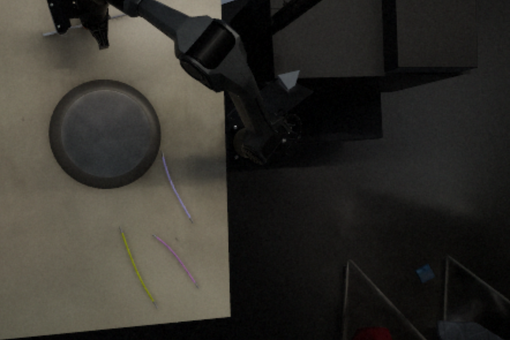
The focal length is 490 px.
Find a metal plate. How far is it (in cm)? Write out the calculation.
Location: (126, 125)
Endpoints: (65, 94), (144, 173)
Apparent size = sqrt((144 - 65)**2 + (173 - 94)**2) = 112 px
Physical size ~ 25.1 cm
Depth = focal length * physical size / apparent size = 490 * 25.1 / 112 = 109.8 cm
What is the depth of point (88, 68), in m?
1.112
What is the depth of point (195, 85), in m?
1.172
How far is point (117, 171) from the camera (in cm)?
111.4
